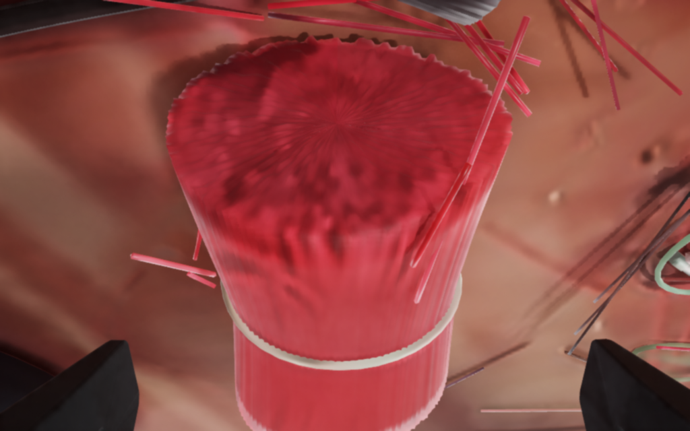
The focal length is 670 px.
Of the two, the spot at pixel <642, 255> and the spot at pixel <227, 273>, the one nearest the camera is the spot at pixel <227, 273>.
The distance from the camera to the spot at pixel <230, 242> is ten centimetres.
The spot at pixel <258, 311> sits twelve centimetres from the camera.
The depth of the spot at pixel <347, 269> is ten centimetres.
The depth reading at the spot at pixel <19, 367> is twenty-two centimetres.
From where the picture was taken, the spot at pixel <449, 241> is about eleven centimetres away.
